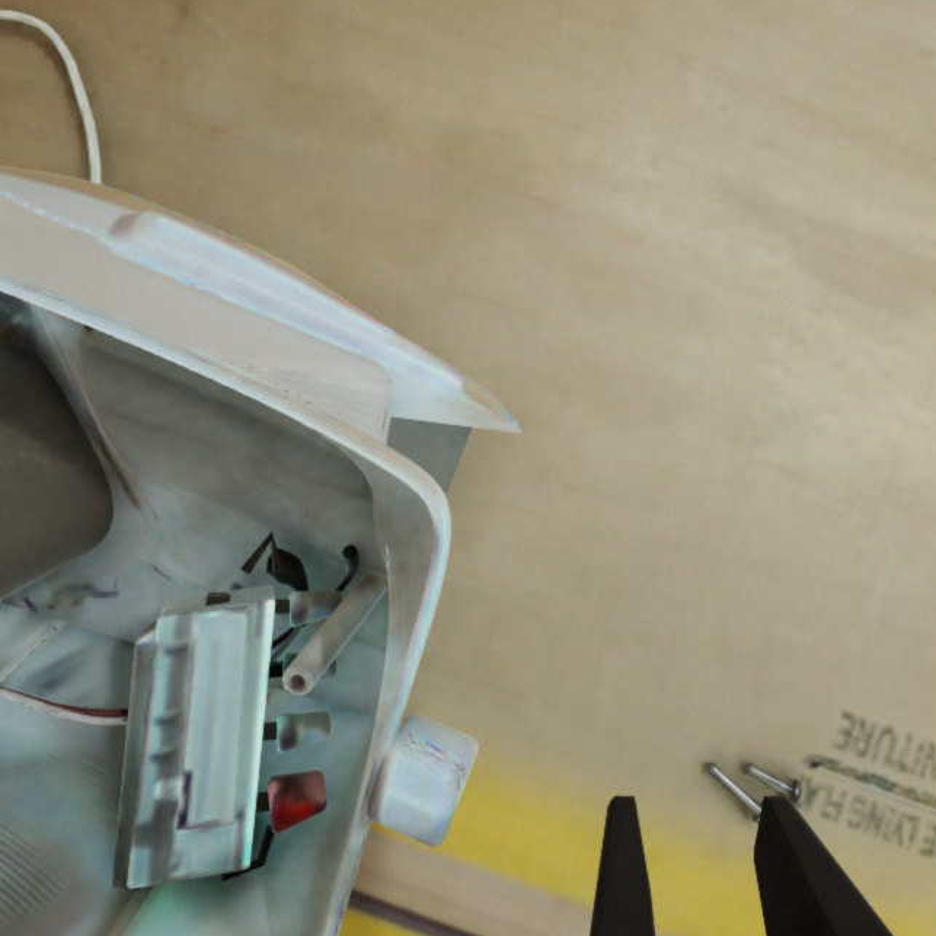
Relative to the end effector, the white power cord seen at (80, 96) falls on the left.
Looking through the wrist camera, the vertical separation between the gripper's forward line and the white power cord seen at (80, 96) is 9.0 centimetres up.
The alignment correction needed for the spot at pixel (539, 933) in the end effector's frame is 2.6 centimetres left and 15.6 centimetres down.
